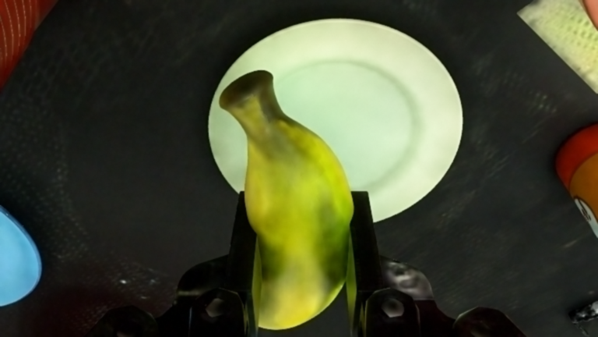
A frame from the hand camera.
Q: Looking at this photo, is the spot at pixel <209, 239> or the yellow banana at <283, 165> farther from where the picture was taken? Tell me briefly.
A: The spot at pixel <209, 239>, it's more distant.
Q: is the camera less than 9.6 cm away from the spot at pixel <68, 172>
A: nope
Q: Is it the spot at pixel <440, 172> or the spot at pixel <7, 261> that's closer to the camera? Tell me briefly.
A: It looks like the spot at pixel <440, 172> is nearer.
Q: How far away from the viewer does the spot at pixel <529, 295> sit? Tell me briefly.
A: It's 25.4 cm away.
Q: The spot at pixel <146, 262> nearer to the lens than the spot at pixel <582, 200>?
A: nope
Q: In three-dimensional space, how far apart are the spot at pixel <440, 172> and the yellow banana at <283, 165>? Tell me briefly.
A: Estimated: 9.9 cm.
